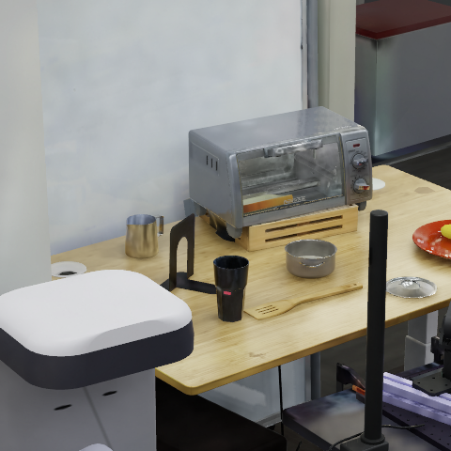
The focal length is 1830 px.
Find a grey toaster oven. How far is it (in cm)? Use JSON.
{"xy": [316, 148], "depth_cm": 428.7}
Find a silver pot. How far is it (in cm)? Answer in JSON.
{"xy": [311, 258], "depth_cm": 413.0}
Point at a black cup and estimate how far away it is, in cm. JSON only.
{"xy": [227, 287], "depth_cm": 388.8}
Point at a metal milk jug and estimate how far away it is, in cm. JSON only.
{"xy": [138, 240], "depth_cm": 422.4}
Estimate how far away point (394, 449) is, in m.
3.614
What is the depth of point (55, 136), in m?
4.220
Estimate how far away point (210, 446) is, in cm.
402.8
